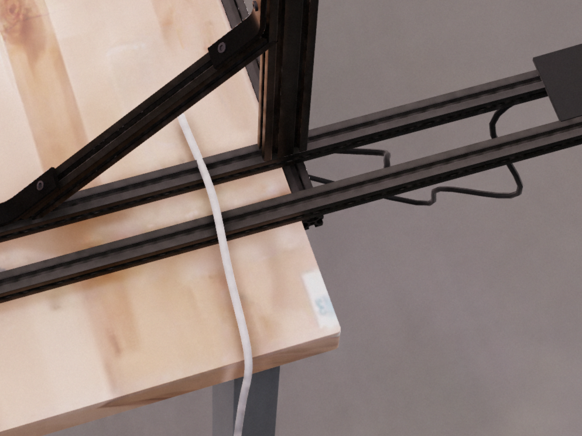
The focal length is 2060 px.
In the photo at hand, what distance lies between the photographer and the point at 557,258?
272.6 cm

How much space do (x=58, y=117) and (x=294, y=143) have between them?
0.703 ft

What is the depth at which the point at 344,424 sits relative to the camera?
2615mm

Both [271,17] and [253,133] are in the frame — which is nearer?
[271,17]

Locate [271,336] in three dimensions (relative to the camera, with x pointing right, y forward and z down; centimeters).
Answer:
(-1.6, 175.0, 10.0)

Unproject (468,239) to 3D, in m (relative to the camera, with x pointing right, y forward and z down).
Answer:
(0.236, 2.734, 0.029)

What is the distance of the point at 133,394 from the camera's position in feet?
5.662

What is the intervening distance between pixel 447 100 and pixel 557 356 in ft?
2.960

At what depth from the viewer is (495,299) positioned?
2697 millimetres

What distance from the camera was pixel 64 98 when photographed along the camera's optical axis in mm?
1844

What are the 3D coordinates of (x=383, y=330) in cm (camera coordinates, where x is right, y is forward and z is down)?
(12.0, 267.3, 14.6)

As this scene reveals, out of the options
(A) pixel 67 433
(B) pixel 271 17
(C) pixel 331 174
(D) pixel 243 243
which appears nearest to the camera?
(B) pixel 271 17

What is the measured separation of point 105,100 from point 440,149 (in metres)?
1.017

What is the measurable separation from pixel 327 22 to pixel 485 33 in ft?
0.725

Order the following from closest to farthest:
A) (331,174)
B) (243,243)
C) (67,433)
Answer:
(243,243) → (67,433) → (331,174)

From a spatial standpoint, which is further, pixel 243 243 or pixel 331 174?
pixel 331 174

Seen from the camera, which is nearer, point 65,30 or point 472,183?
point 65,30

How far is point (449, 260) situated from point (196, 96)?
3.637 ft

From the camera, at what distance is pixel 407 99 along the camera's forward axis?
2.825 m

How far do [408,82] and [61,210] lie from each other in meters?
1.137

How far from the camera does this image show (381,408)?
8.614 feet

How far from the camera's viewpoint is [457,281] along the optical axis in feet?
8.880

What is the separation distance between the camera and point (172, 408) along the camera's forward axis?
2616 mm
